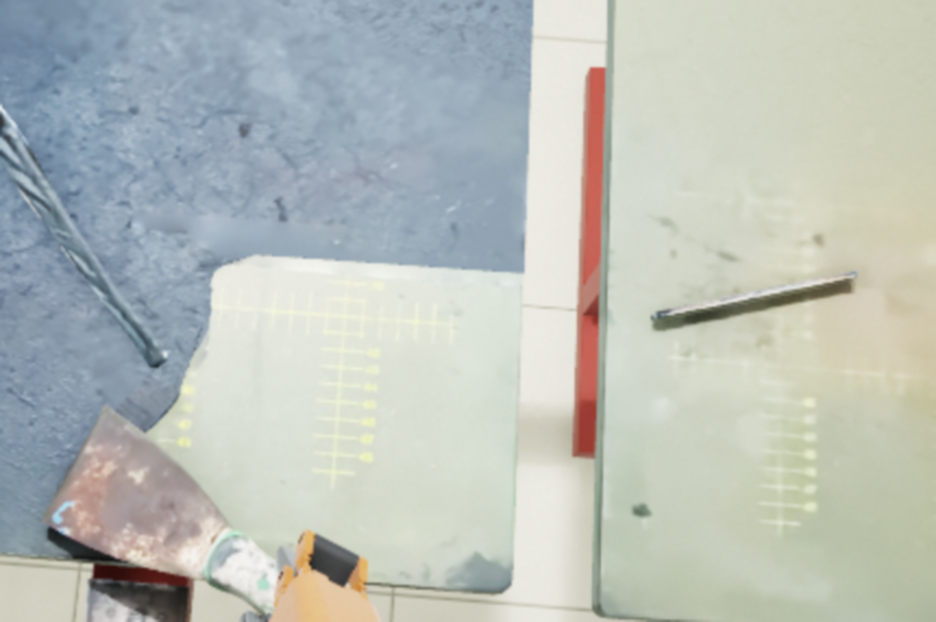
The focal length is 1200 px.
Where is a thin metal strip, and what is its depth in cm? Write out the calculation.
Pixel: (832, 281)
Endpoints: (651, 317), (857, 275)
Size in the image = √((857 - 651)² + (317 - 275)²) = 210 px
Physical size ≈ 12.1 cm
Distance = focal length · physical size / size in the image = 1200 · 12.1 / 210 = 69.1 cm
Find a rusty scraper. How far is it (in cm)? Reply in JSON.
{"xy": [127, 520], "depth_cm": 62.9}
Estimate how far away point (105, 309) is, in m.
0.675
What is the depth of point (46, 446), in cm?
65.9
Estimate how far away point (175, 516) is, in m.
0.623
